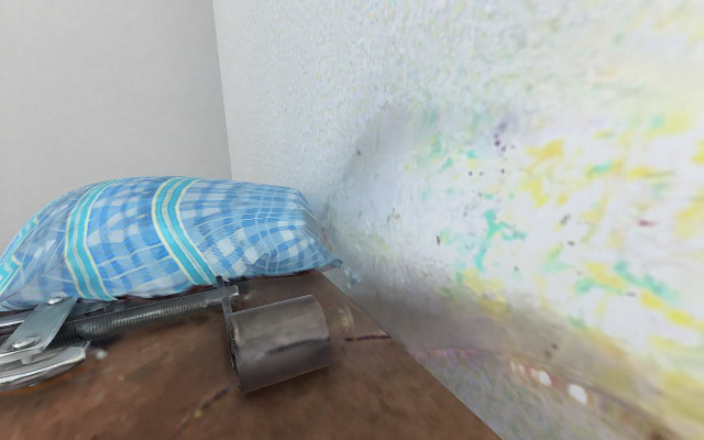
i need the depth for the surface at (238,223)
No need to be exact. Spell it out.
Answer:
eleven inches
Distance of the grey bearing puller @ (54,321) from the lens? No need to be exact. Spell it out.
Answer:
nine inches
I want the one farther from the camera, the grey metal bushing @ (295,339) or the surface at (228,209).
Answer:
the surface at (228,209)
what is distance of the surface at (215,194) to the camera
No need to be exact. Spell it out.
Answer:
thirteen inches
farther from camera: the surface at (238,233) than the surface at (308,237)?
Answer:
no
